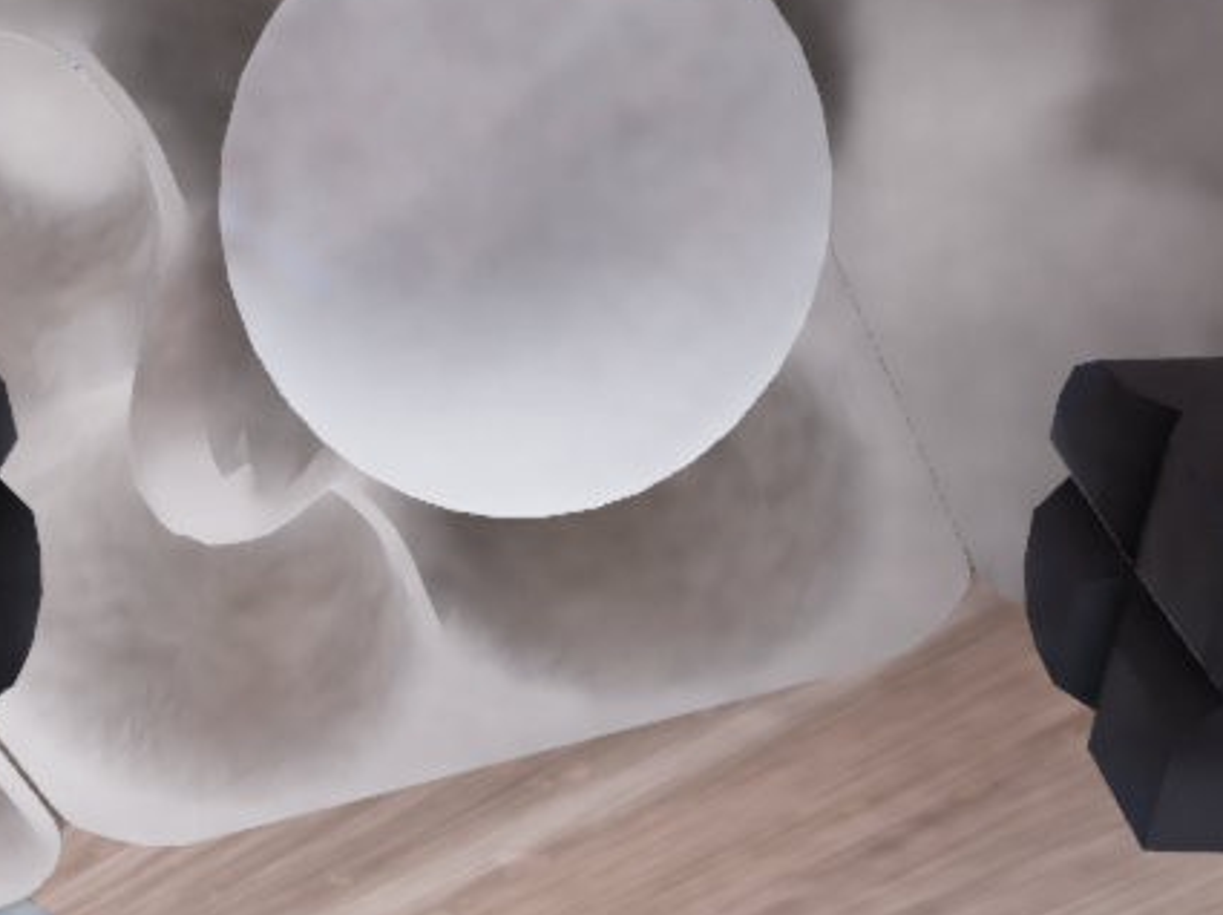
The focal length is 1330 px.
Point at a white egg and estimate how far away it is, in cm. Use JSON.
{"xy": [470, 289], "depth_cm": 7.2}
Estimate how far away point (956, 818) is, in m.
0.185
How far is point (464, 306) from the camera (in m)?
0.072
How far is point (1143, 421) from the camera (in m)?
0.061
